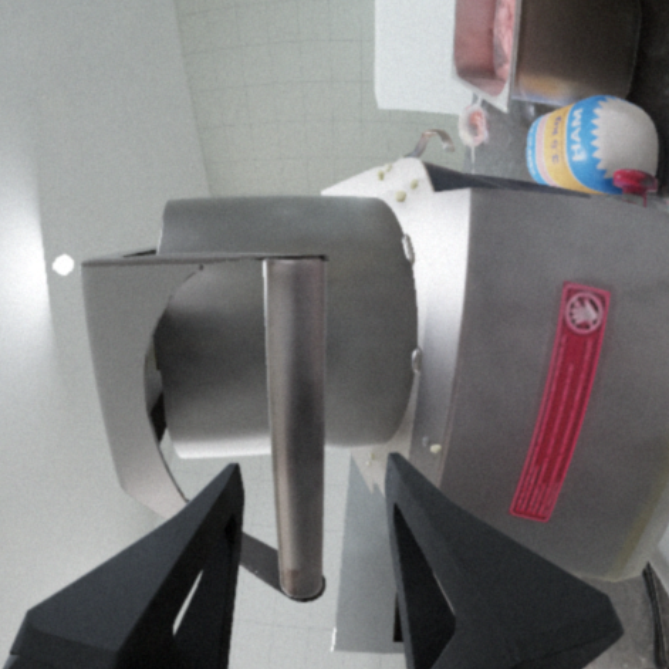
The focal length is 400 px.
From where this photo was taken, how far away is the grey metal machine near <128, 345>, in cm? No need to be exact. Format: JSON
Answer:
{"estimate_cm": 14}
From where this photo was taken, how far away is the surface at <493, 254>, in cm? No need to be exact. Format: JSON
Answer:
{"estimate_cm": 17}
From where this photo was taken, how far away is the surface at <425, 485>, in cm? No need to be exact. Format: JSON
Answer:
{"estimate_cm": 9}
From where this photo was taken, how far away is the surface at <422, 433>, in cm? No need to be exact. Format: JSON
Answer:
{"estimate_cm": 22}
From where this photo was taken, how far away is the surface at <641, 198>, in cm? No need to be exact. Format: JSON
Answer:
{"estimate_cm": 25}
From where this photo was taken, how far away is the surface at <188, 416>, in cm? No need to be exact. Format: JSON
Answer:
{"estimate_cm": 22}
